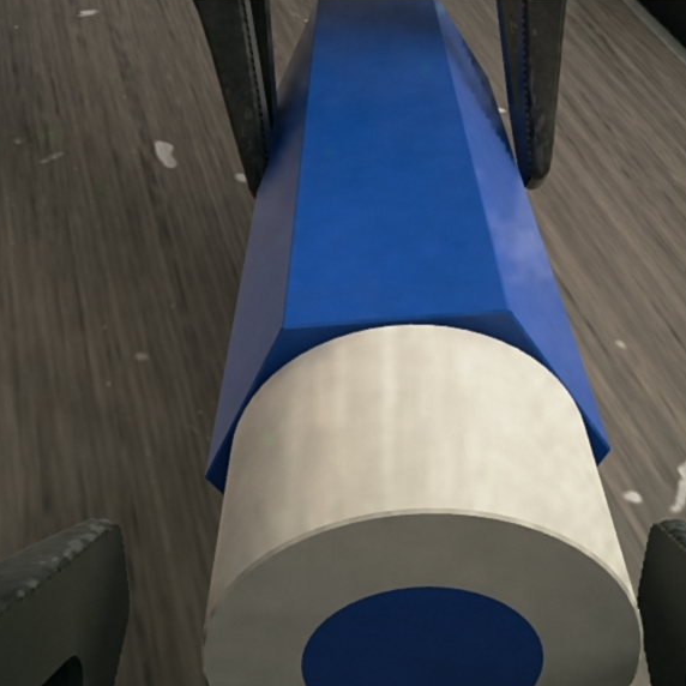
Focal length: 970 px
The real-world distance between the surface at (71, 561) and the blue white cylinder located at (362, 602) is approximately 1.2 inches.
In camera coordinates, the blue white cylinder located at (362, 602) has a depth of 3.3 inches.
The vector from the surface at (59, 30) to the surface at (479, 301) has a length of 10.0 inches.
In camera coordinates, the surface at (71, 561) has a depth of 3.7 inches.
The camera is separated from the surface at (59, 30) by 12.2 inches.
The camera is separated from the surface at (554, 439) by 3.5 inches.
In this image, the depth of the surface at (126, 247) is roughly 9.5 inches.
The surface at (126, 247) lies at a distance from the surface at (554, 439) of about 6.8 inches.
